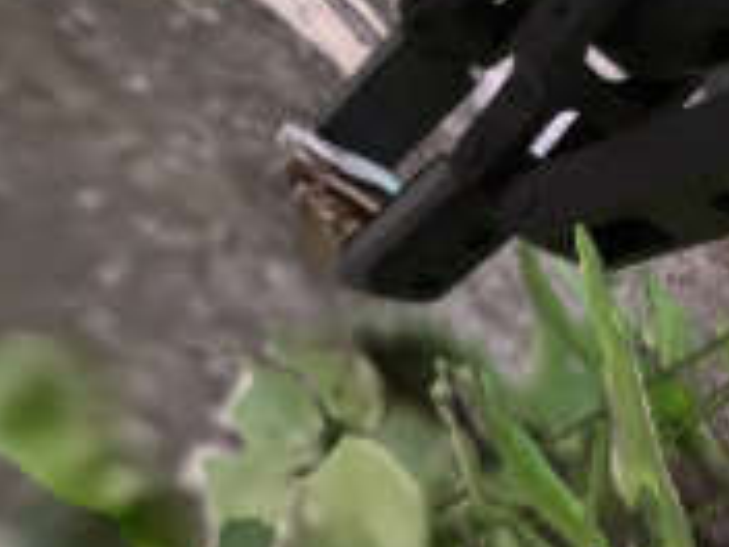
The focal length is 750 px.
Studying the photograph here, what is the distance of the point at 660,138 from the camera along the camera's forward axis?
0.105m

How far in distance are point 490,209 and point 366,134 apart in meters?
0.058

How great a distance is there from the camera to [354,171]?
0.184 metres

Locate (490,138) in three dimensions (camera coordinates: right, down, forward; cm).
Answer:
(2.4, -2.5, 13.7)

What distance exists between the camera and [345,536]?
107 mm

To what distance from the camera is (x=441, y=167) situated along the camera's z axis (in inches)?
5.82

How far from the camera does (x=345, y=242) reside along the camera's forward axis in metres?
0.167

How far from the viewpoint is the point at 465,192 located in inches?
5.76

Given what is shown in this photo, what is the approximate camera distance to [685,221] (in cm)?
11.2

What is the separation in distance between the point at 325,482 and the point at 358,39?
0.588 feet

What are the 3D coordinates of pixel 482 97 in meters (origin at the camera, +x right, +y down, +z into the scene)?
(0.049, -0.070, 0.297)

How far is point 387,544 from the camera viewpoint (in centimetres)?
11.2

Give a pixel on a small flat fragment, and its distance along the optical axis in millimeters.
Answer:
(321, 176), 178 millimeters

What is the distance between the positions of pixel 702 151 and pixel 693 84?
0.043 m
